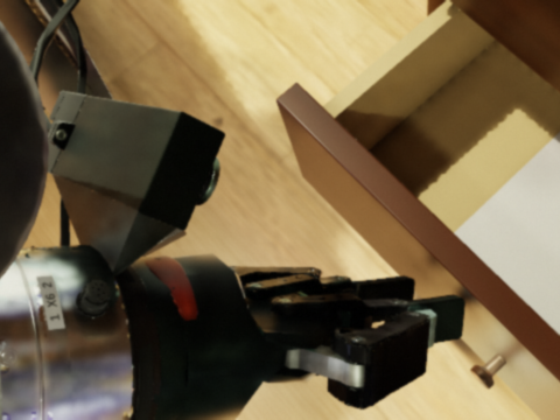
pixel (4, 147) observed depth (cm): 19
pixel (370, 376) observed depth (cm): 33
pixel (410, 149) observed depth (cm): 52
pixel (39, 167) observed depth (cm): 21
